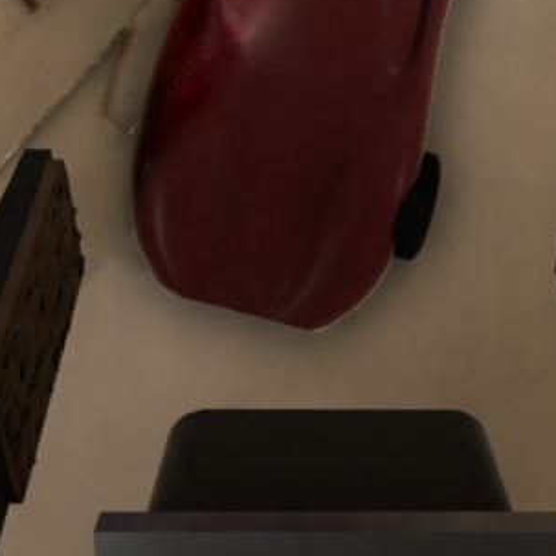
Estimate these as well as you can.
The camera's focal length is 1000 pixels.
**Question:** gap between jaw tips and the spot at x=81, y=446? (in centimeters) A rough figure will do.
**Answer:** 13cm.

